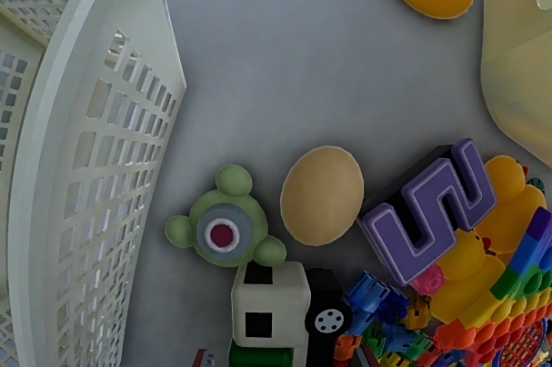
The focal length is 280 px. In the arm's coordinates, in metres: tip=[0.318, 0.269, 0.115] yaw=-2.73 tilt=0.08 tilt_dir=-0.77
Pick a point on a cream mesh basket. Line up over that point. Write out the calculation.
Cream mesh basket: pixel (95, 182)
Going straight down, the gripper lands at: (281, 327)
Gap right in the image ~ -0.105 m
Gap up in the image ~ 0.082 m
Image right, in the arm's axes = (cos(yaw), sin(yaw)) = (cos(-2.73), sin(-2.73)) = (-0.916, -0.400)
Image up, in the arm's axes = (-sin(yaw), cos(yaw)) = (0.400, -0.916)
Move = gap right * image right + gap up * image up = -0.105 * (-0.916, -0.400) + 0.082 * (0.400, -0.916) = (0.129, -0.033) m
Goal = tip + move = (0.318, 0.269) + (0.129, -0.033) = (0.447, 0.236) m
Length of the move = sqrt(0.129**2 + (-0.033)**2) = 0.133 m
Already lined up (within 0.02 m)? 0.133 >= 0.02, so no
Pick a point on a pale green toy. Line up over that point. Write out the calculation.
Pale green toy: pixel (237, 216)
Going straight down, the gripper lands at: (281, 327)
Gap right in the image ~ -0.021 m
Gap up in the image ~ 0.069 m
Image right, in the arm's axes = (cos(yaw), sin(yaw)) = (cos(-2.73), sin(-2.73)) = (-0.916, -0.400)
Image up, in the arm's axes = (-sin(yaw), cos(yaw)) = (0.400, -0.916)
Move = gap right * image right + gap up * image up = -0.021 * (-0.916, -0.400) + 0.069 * (0.400, -0.916) = (0.047, -0.055) m
Goal = tip + move = (0.318, 0.269) + (0.047, -0.055) = (0.365, 0.214) m
Length of the move = sqrt(0.047**2 + (-0.055)**2) = 0.072 m
Already lined up (within 0.02 m)? 0.072 >= 0.02, so no
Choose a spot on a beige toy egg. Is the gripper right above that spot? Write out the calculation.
Beige toy egg: pixel (331, 193)
Going straight down, the gripper lands at: (281, 327)
Gap right in the image ~ 0.016 m
Gap up in the image ~ 0.081 m
Image right, in the arm's axes = (cos(yaw), sin(yaw)) = (cos(-2.73), sin(-2.73)) = (-0.916, -0.400)
Image up, in the arm's axes = (-sin(yaw), cos(yaw)) = (0.400, -0.916)
Move = gap right * image right + gap up * image up = 0.016 * (-0.916, -0.400) + 0.081 * (0.400, -0.916) = (0.018, -0.081) m
Goal = tip + move = (0.318, 0.269) + (0.018, -0.081) = (0.336, 0.188) m
Length of the move = sqrt(0.018**2 + (-0.081)**2) = 0.083 m
Lined up (within 0.02 m)? 0.083 >= 0.02, so no
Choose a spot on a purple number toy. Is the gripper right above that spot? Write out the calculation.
Purple number toy: pixel (440, 186)
Going straight down, the gripper lands at: (281, 327)
Gap right in the image ~ 0.069 m
Gap up in the image ~ 0.082 m
Image right, in the arm's axes = (cos(yaw), sin(yaw)) = (cos(-2.73), sin(-2.73)) = (-0.916, -0.400)
Image up, in the arm's axes = (-sin(yaw), cos(yaw)) = (0.400, -0.916)
Move = gap right * image right + gap up * image up = 0.069 * (-0.916, -0.400) + 0.082 * (0.400, -0.916) = (-0.030, -0.103) m
Goal = tip + move = (0.318, 0.269) + (-0.030, -0.103) = (0.288, 0.166) m
Length of the move = sqrt((-0.030)**2 + (-0.103)**2) = 0.107 m
Lined up (within 0.02 m)? 0.107 >= 0.02, so no
